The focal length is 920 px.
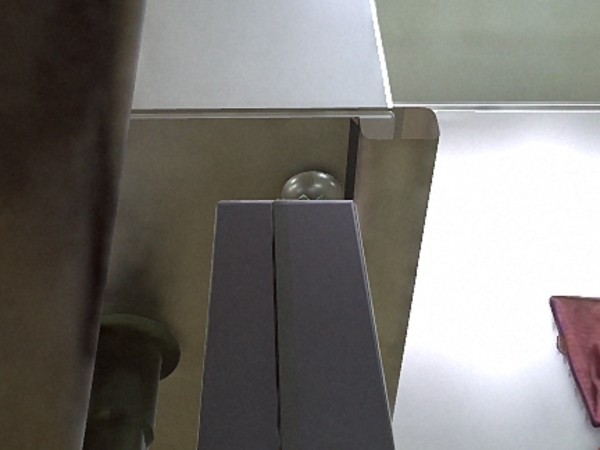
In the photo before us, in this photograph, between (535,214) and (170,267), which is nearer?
(170,267)

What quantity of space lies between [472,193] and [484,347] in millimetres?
268

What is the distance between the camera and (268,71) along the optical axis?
0.440 feet

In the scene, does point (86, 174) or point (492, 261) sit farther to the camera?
point (492, 261)

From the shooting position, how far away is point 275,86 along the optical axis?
0.431 ft

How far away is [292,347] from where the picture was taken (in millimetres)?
58

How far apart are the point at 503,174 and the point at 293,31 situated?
46.84 inches

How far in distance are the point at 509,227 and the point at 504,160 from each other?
0.452 ft

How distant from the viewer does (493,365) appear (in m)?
1.05

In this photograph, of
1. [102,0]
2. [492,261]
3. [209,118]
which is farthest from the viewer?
[492,261]

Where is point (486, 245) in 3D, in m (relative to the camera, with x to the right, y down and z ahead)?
(0.239, 0.026, 1.194)

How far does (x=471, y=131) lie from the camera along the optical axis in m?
1.37

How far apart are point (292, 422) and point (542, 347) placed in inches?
42.01

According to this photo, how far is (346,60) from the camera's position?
137mm

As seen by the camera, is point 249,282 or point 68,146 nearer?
point 68,146

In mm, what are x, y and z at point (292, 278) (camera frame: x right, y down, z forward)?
(-1, 4, 64)

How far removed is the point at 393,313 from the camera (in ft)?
0.48

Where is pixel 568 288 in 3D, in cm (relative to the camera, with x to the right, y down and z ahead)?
(32.9, 7.7, 114.4)

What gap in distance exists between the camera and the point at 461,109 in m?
1.40

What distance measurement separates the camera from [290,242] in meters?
0.07

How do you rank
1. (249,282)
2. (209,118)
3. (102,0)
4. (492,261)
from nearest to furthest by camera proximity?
(102,0), (249,282), (209,118), (492,261)

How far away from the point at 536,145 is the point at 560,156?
38 mm
